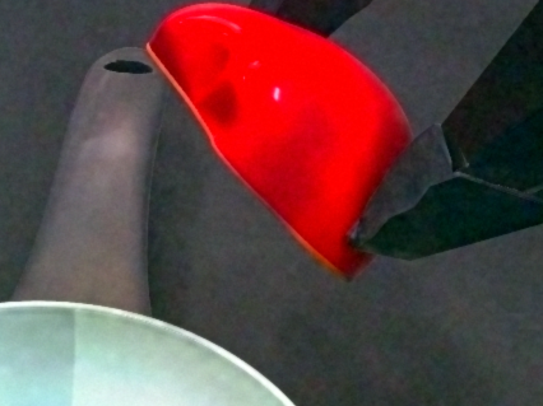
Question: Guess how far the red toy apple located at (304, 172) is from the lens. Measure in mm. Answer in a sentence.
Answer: Seen from the camera, the red toy apple located at (304, 172) lies at a depth of 349mm.

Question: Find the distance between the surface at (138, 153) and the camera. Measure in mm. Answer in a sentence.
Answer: The camera is separated from the surface at (138, 153) by 426mm.

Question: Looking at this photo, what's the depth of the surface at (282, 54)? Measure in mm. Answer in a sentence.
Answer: The surface at (282, 54) sits 352mm from the camera.

